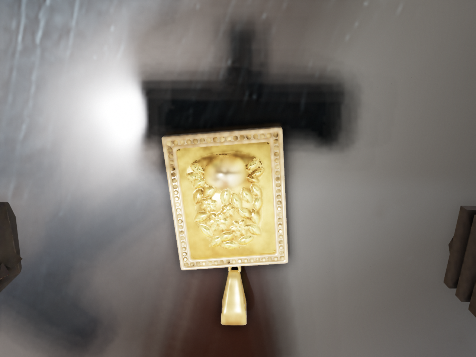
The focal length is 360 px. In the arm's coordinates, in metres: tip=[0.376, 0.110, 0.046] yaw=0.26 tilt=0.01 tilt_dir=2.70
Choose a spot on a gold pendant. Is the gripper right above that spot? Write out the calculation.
Gold pendant: at (221, 187)
Where the gripper would land: (239, 166)
Offset right in the image ≈ -0.005 m
Offset up in the image ≈ -0.008 m
Image right, in the arm's axes = (cos(yaw), sin(yaw)) = (cos(0.26), sin(0.26)) = (0.966, 0.257)
Image up, in the arm's axes = (-sin(yaw), cos(yaw)) = (-0.257, 0.966)
Move = offset right · image right + offset up · image up = -0.005 · (0.966, 0.257) + (-0.008) · (-0.257, 0.966) = (-0.003, -0.009) m
New position = tip + move = (0.376, 0.110) + (-0.003, -0.009) = (0.373, 0.101) m
Length of the move = √((-0.003)² + (-0.009)²) = 0.009 m
Lined up (within 0.02 m)? 0.009 < 0.02, so yes
